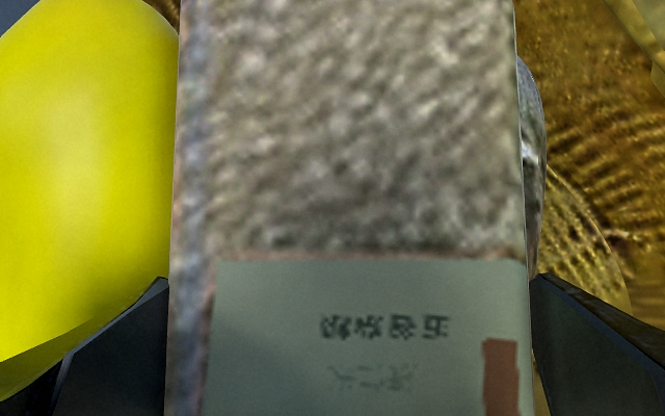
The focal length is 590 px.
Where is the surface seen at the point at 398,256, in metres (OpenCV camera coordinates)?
(0.015, 0.011, 0.135)

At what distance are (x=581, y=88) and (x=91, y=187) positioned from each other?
0.554 feet

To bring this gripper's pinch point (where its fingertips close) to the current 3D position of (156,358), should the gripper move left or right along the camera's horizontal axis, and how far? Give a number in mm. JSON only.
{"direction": "left", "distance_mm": 43}

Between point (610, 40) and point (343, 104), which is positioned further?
point (610, 40)

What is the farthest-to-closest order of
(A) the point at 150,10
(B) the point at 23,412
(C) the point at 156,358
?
(A) the point at 150,10
(C) the point at 156,358
(B) the point at 23,412

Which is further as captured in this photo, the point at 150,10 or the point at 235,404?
the point at 150,10

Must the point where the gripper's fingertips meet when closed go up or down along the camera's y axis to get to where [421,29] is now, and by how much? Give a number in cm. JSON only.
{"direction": "up", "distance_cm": 6.0}

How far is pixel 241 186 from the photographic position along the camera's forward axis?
14.0 cm

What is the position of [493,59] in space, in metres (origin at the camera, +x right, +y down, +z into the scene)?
(0.039, -0.036, 0.144)

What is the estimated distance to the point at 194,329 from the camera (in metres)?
0.134

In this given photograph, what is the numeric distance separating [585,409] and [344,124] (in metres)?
0.080

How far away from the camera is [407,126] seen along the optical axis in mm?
141

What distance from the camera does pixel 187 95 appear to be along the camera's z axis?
0.146 meters

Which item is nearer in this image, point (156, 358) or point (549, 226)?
point (156, 358)

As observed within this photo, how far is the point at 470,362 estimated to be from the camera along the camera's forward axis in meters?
0.130

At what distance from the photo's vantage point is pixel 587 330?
0.348ft

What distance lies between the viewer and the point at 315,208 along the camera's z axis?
5.44 inches

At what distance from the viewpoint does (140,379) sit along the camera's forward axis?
0.120 metres

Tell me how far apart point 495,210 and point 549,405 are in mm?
45

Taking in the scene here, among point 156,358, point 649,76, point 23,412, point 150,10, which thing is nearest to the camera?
point 23,412

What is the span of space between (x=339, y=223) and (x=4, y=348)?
0.315ft

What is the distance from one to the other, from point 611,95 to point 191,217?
0.491 feet

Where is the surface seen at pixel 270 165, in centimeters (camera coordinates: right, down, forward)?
(-1.5, -1.0, 14.1)

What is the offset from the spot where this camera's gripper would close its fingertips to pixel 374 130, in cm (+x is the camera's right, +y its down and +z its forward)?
(0.6, -3.4, 0.1)

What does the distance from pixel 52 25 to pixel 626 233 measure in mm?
206

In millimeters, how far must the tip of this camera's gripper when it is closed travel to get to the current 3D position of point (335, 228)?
12

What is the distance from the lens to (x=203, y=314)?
134 mm
